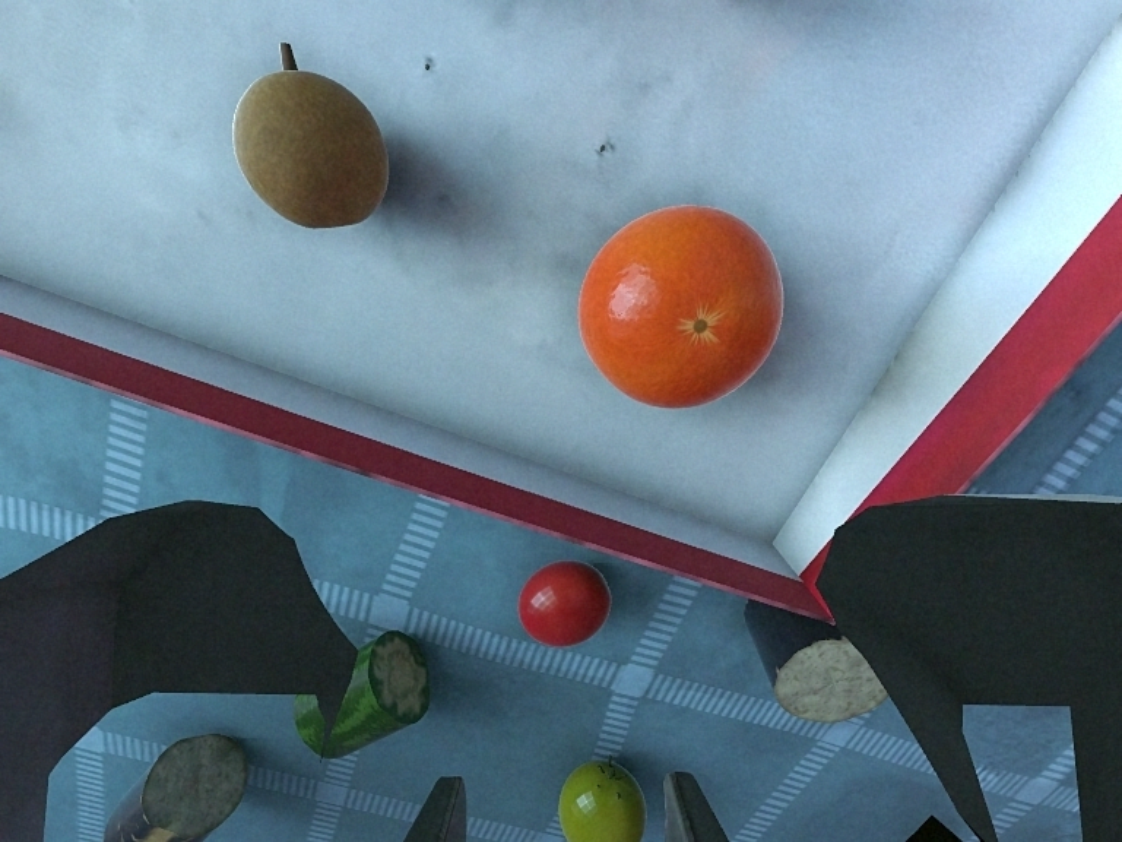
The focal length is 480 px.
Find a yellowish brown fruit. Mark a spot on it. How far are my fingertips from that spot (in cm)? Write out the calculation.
Where the fingertips would meet: pixel (565, 792), depth ≈ 9.7 cm
Yellowish brown fruit: pixel (313, 127), depth ≈ 8.7 cm
Ahead = object depth − fingertip depth = 8.7 − 9.7 = -1.0 cm
Right of the fingertips ≈ -4.5 cm
Down from the fingertips ≈ -12.7 cm
Straight-line distance = √(ahead² + right² + down²) = √((-1.0)² + (-4.5)² + (-12.7)²) = 13.5 cm
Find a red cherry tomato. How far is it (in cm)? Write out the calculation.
Pixel: (551, 598)
Edge pixels: (518, 603), (610, 603)
Size in pixels = 610 − 518 = 92 px
Actual size ≈ 2.7 cm
Depth = focal length × actual size ÷ size in pixels = 480 × 2.7 ÷ 92 = 14.1 cm
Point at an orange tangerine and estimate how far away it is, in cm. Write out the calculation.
Pixel: (691, 310)
Edge pixels: (607, 380), (756, 231)
Size in pixels = √((756 − 607)² + (380 − 231)²) = 211 px
Actual size ≈ 4.1 cm
Depth = focal length × actual size ÷ size in pixels = 480 × 4.1 ÷ 211 = 9.3 cm
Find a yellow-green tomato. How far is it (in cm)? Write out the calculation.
Pixel: (604, 813)
Edge pixels: (559, 798), (644, 798)
Size in pixels = 644 − 559 = 85 px
Actual size ≈ 3.1 cm
Depth = focal length × actual size ÷ size in pixels = 480 × 3.1 ÷ 85 = 17.5 cm
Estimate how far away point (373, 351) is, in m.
0.131
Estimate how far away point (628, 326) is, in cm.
9.4
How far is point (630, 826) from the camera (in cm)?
17.0
